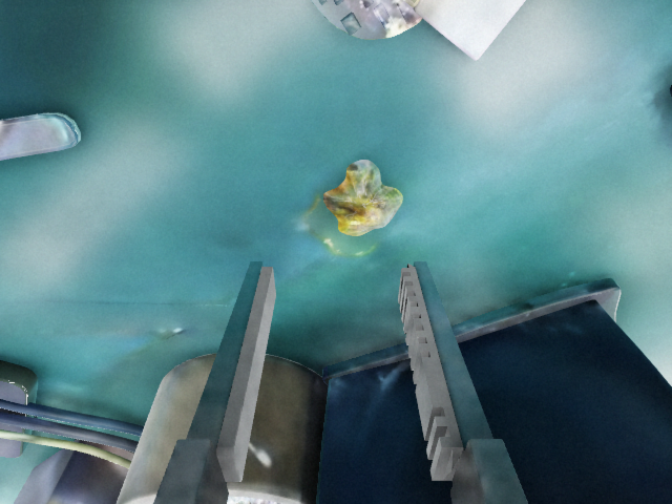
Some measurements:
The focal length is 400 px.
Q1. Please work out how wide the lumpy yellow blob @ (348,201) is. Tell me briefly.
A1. Something like 2 centimeters.

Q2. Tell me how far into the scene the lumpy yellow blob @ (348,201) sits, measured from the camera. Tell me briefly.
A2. About 12 centimeters from the camera.

